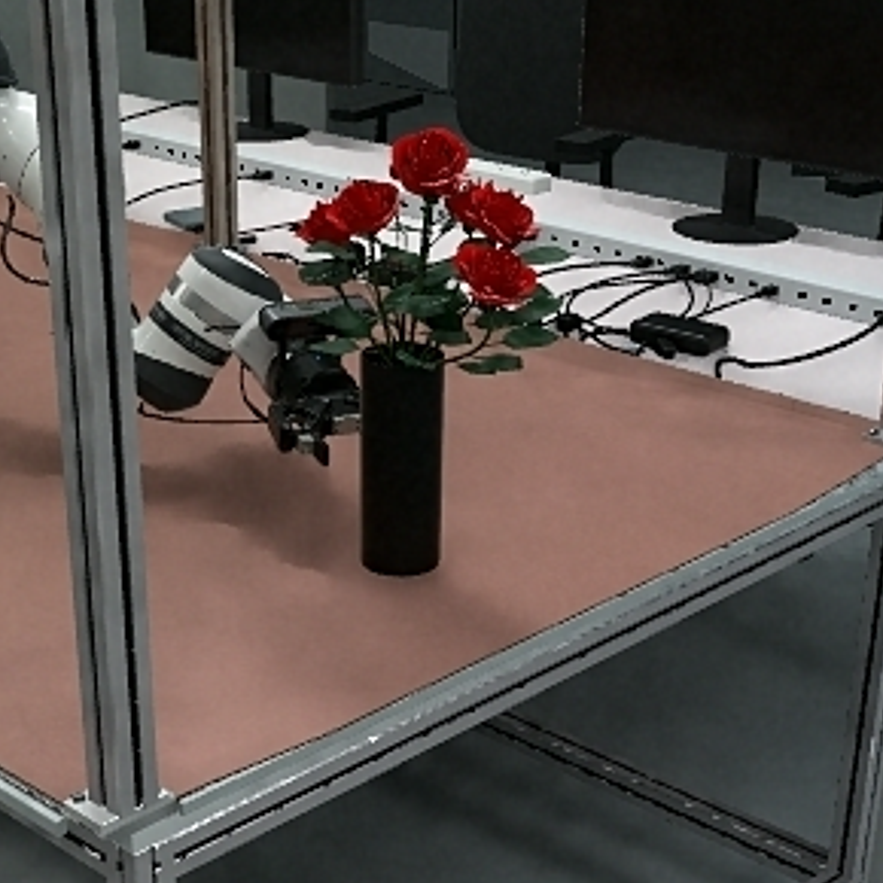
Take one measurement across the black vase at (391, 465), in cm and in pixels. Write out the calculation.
Real size ≈ 7.6 cm
Endpoints: (360, 465), (440, 465)
Size in pixels = 440 − 360 = 80 px
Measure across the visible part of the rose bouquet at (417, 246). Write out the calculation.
Real size ≈ 24.3 cm
Endpoints: (295, 232), (556, 262)
Size in pixels = √((556 − 295)² + (262 − 232)²) = 263 px
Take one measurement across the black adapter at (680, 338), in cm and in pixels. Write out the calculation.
Real size ≈ 12.4 cm
Endpoints: (630, 328), (724, 347)
Size in pixels = √((724 − 630)² + (347 − 328)²) = 96 px
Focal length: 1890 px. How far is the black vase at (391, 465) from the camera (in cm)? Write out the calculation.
Depth = focal length × real size / size in pixels = 1890 × 7.6 / 80 = 179.6 cm
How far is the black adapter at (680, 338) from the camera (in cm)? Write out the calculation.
Depth = focal length × real size / size in pixels = 1890 × 12.4 / 96 = 244.1 cm
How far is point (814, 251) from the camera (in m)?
2.883
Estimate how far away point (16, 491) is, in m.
2.035
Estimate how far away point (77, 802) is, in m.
1.443
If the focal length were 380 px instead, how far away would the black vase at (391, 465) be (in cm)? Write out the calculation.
Depth = focal length × real size / size in pixels = 380 × 7.6 / 80 = 36.1 cm
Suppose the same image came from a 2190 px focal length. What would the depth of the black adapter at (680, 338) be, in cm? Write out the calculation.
Depth = focal length × real size / size in pixels = 2190 × 12.4 / 96 = 282.9 cm
